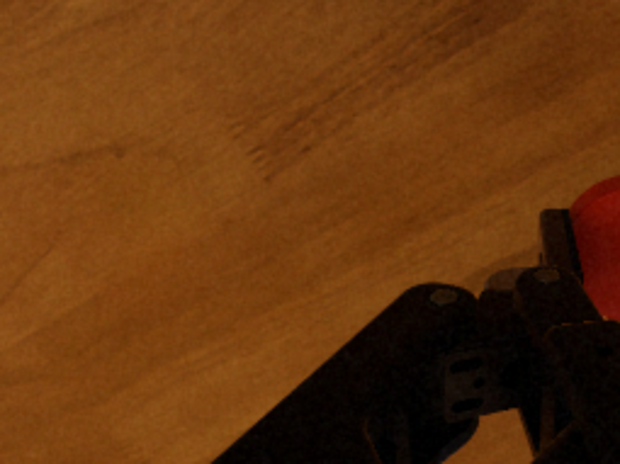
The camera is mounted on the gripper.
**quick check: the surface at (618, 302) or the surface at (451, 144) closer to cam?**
the surface at (618, 302)

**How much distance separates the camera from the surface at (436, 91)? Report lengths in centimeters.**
about 21.4 cm

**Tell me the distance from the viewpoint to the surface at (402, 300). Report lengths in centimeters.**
about 11.9 cm

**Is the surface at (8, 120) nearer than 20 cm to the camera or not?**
no

